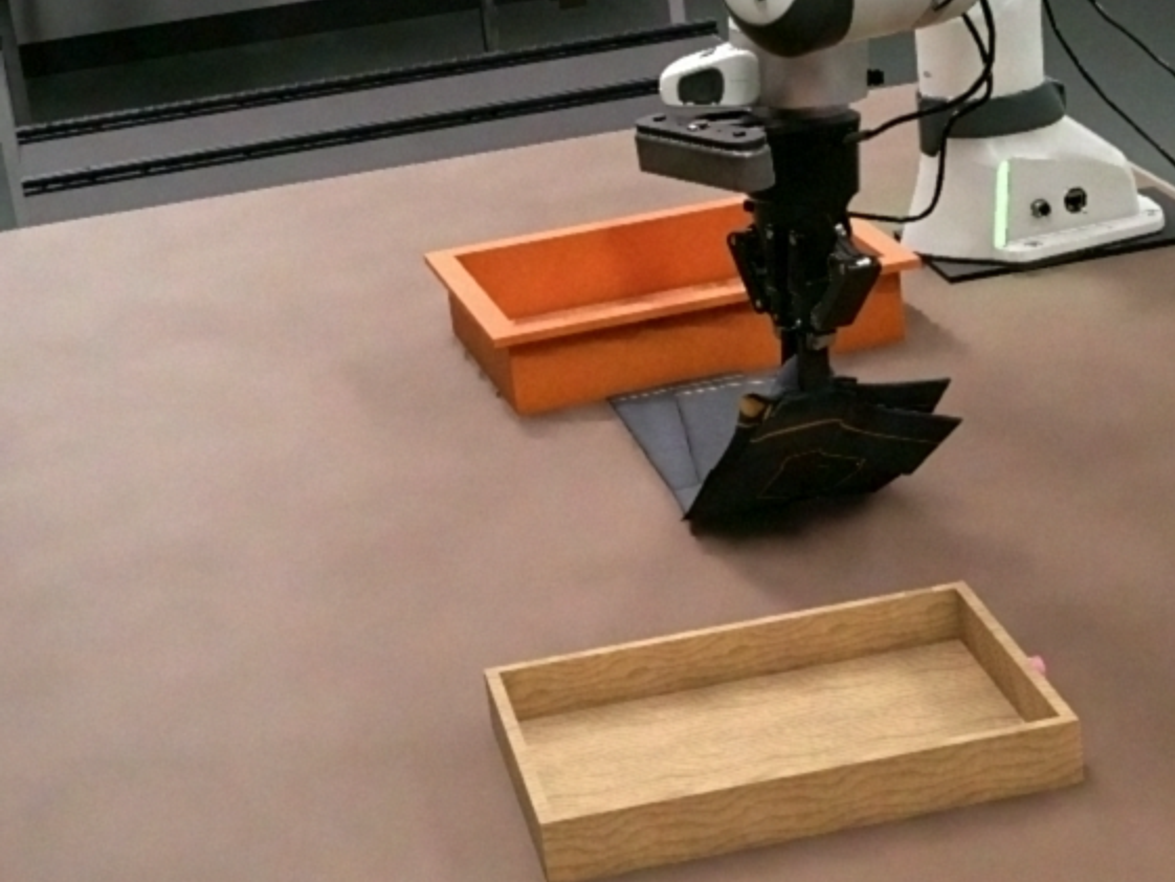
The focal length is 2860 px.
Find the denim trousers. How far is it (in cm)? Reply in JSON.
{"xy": [767, 432], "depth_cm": 187.9}
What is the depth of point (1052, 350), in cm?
230.1
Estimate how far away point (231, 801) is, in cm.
169.0
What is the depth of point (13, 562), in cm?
210.9
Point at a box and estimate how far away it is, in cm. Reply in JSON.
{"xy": [757, 757], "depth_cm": 165.8}
